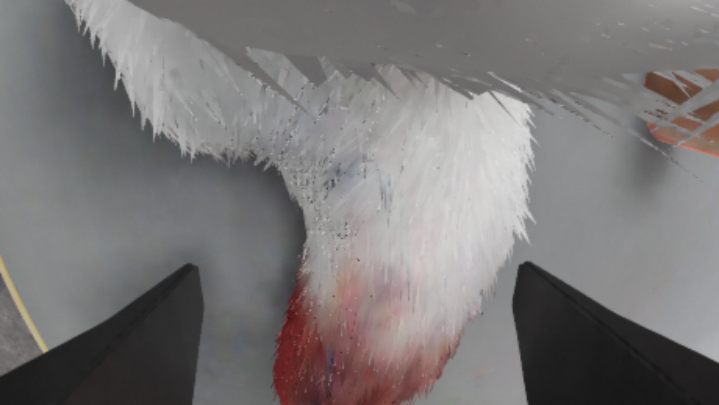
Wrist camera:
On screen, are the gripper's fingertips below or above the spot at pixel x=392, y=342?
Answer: above
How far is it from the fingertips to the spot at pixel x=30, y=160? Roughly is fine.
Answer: approx. 12 centimeters
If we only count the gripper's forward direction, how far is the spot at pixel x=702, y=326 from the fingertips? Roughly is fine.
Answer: approx. 10 centimeters
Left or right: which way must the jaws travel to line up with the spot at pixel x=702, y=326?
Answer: right
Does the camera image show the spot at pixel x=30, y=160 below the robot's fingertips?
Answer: no
